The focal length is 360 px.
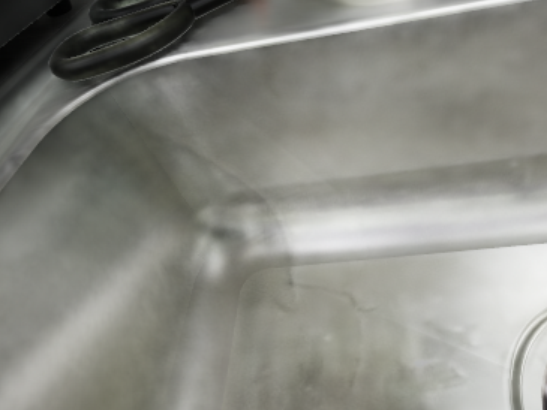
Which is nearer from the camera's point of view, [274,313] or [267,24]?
[267,24]

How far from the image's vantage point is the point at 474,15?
0.436 ft

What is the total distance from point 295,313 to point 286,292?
0.01 m

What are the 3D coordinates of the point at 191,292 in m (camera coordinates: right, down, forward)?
(-0.047, 0.052, 0.226)

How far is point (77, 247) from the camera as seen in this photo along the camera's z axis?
0.16 meters

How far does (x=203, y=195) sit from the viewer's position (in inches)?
8.94

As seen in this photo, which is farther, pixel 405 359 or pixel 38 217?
pixel 405 359

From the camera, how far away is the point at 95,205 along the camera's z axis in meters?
0.17

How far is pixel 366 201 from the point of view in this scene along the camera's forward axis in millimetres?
222

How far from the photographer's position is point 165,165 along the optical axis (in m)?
0.20

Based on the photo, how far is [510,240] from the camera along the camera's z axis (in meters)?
0.20

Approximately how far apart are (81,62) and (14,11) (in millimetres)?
75

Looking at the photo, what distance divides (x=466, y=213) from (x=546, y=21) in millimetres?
112

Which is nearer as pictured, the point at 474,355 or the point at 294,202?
the point at 474,355

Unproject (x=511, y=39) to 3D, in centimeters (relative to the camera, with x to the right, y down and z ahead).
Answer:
(10.2, -7.1, 13.8)

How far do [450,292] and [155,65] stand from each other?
0.622 feet

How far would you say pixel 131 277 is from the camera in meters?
0.19
